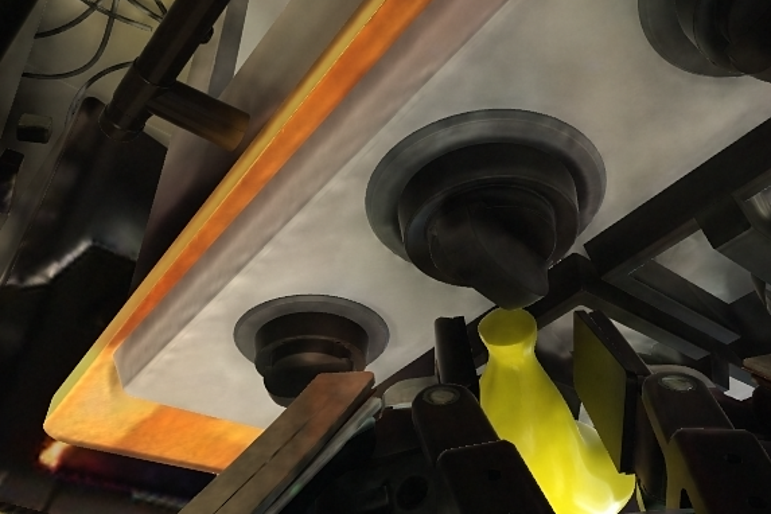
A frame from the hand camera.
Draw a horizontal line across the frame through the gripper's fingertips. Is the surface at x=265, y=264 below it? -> No
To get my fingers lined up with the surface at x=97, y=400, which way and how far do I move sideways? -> Left 147 mm
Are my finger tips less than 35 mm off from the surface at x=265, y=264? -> No
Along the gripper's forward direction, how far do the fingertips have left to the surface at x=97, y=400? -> 92 mm
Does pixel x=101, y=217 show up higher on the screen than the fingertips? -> Yes
